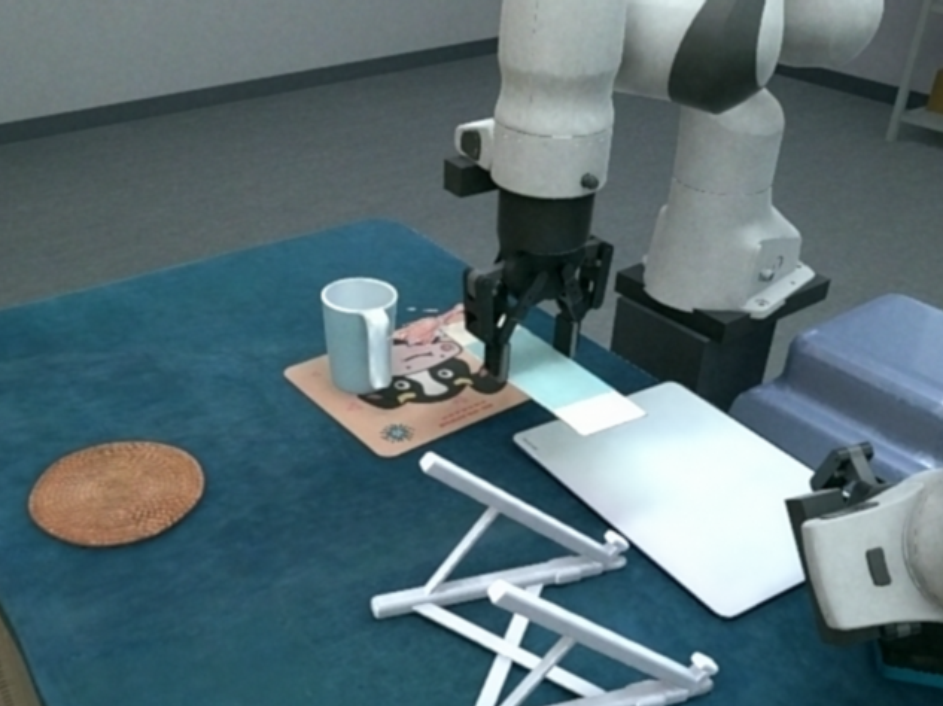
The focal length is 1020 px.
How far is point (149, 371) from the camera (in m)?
1.112
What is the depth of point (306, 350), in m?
1.155
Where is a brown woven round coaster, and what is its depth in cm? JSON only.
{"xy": [108, 492], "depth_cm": 92.4}
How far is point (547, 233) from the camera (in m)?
0.775
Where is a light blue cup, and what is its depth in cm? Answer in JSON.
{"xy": [349, 349], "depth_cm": 103.5}
